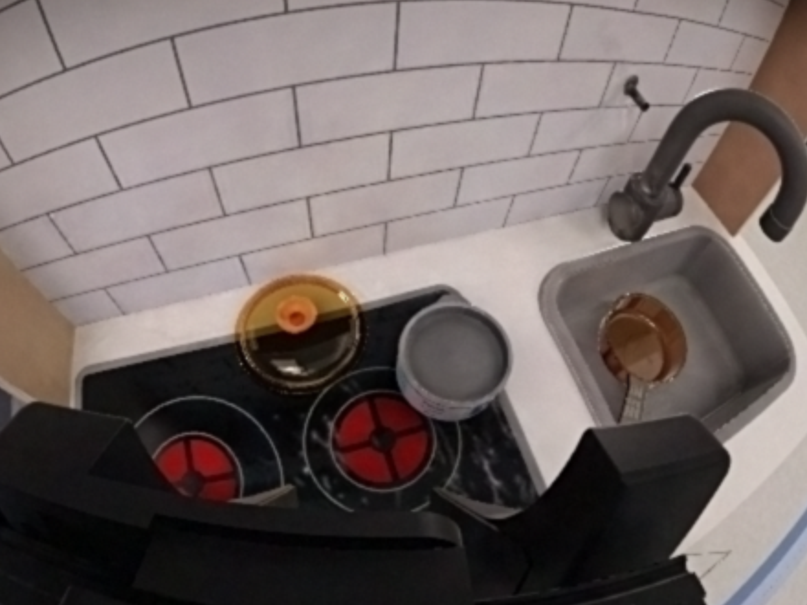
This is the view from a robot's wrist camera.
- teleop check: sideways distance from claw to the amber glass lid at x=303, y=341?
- 3.8cm to the left or so.
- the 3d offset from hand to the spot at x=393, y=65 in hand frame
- To get to the spot at x=393, y=65: 1.3cm to the right, 15.2cm up and 10.9cm forward.
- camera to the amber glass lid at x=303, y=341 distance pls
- About 25.0cm from the camera.
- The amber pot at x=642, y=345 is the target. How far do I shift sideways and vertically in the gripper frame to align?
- In the end effector's frame, pointing the fingers straight at the amber pot at x=642, y=345 calls for a shift of 24.7cm to the right and 5.5cm down.
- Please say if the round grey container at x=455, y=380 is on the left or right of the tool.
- Right.
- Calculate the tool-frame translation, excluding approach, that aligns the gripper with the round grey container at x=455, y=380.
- To line the gripper up with the round grey container at x=455, y=380 in its own frame, it should move 4.9cm to the right and 1.2cm down.
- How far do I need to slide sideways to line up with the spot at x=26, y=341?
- From here, 21.0cm to the left.
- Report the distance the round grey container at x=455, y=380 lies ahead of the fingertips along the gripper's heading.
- Roughly 9.3cm.
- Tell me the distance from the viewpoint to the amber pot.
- Depth: 33.5cm.
